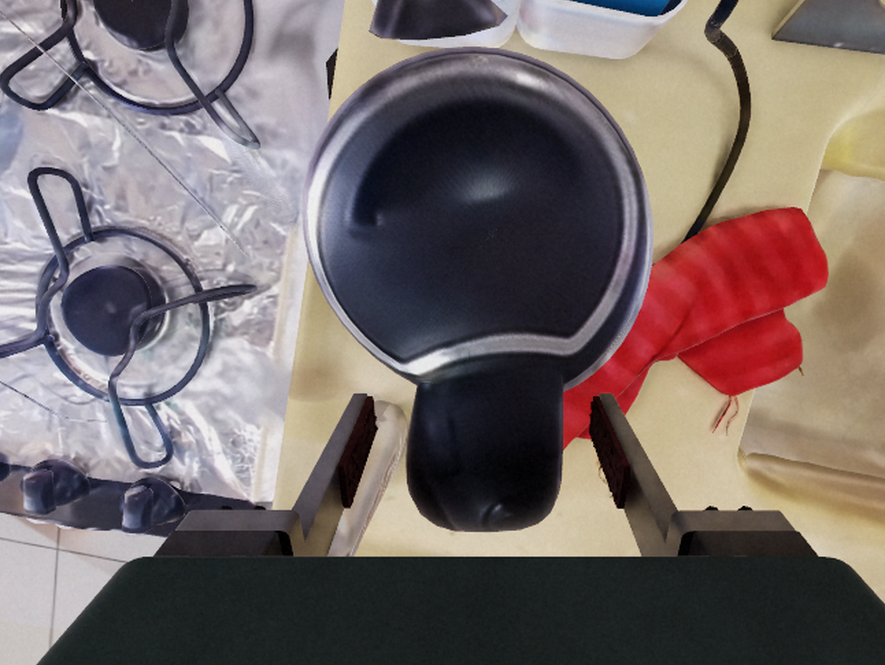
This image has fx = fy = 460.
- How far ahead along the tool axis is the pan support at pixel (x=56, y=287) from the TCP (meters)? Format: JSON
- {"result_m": 0.172}
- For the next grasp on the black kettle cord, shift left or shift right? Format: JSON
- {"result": "right"}
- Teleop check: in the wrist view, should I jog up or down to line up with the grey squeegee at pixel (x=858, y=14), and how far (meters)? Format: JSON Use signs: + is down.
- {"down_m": -0.166}
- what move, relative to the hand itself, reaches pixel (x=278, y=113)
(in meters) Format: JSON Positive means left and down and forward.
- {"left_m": 0.157, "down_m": -0.112, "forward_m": 0.243}
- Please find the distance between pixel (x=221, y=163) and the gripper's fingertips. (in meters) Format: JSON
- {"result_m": 0.320}
